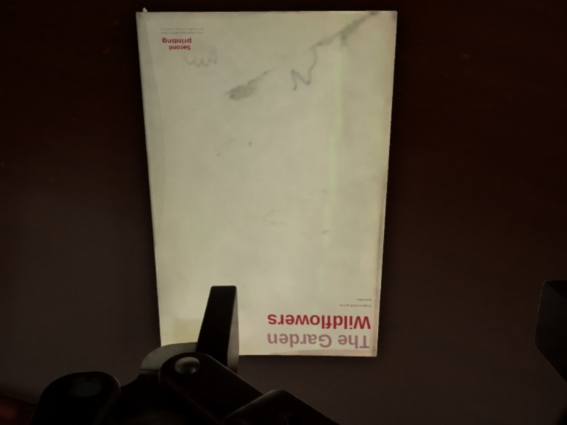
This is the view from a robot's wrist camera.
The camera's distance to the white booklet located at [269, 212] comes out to 29 centimetres.
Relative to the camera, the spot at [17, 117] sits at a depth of 29 centimetres.
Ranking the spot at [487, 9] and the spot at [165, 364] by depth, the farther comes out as the spot at [487, 9].
